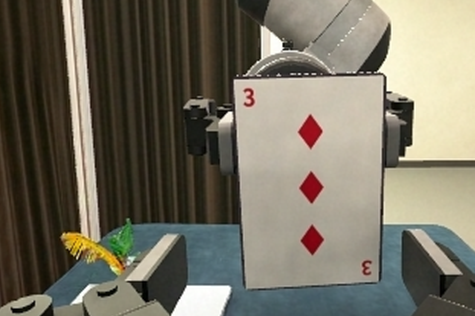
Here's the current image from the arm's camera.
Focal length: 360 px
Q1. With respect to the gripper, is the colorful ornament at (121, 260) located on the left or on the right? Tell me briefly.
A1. Left, no doubt.

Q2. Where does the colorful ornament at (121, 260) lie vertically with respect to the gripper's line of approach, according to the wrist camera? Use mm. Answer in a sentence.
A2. You need 169 mm down.

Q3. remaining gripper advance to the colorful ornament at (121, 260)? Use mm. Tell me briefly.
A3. Roughly 329 mm ahead of the tips.

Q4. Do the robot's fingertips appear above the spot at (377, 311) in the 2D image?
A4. Yes.

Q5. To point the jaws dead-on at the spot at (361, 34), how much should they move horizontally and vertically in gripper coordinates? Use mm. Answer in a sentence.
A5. The alignment correction needed for the spot at (361, 34) in the end effector's frame is 65 mm right and 117 mm up.

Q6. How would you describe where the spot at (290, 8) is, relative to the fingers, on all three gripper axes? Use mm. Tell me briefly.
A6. Roughly 3 mm left, 141 mm up and 221 mm forward.

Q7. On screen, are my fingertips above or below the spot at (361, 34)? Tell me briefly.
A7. In the photo, the fingertips are below the spot at (361, 34).

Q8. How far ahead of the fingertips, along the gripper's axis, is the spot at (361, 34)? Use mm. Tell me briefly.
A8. Something like 222 mm.

